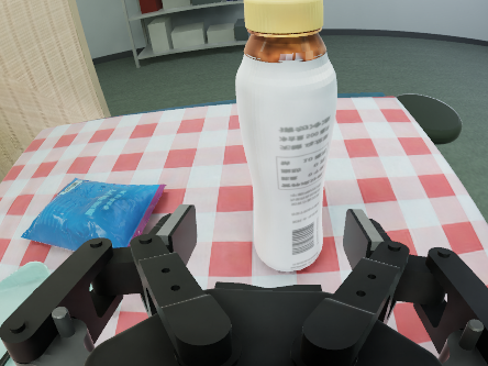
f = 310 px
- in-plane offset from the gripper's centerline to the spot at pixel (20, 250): 0.309 metres to the left, then 0.101 metres down
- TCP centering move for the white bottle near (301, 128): 0.016 metres to the right, then 0.044 metres up
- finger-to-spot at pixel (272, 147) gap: 0.047 metres
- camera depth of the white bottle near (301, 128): 0.167 metres
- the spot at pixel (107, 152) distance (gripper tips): 0.373 metres
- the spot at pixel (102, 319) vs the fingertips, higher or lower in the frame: lower
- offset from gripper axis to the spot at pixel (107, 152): 0.250 metres to the left, then 0.016 metres down
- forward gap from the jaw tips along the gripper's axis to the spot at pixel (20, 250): 0.110 metres
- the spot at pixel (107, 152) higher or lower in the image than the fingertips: higher
